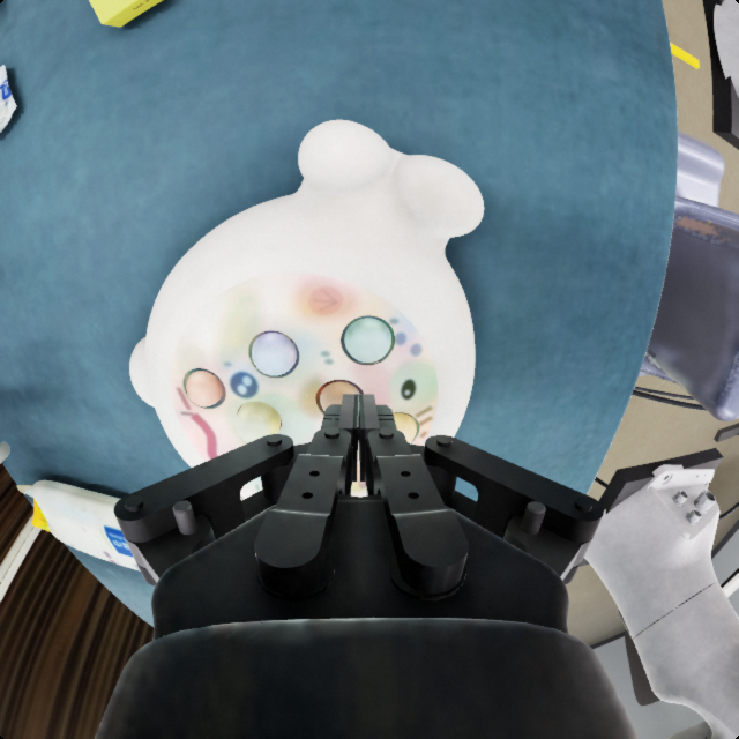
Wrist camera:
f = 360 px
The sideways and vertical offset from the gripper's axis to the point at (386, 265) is 12 millimeters to the right and 65 millimeters up.
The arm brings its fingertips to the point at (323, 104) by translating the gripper 18 millimeters to the left, 153 millimeters up and 43 millimeters forward.
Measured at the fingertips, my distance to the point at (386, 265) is 68 millimeters.
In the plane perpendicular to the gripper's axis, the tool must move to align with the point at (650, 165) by 194 millimeters to the right and 149 millimeters up.
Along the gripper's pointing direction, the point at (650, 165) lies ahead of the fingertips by 46 millimeters.
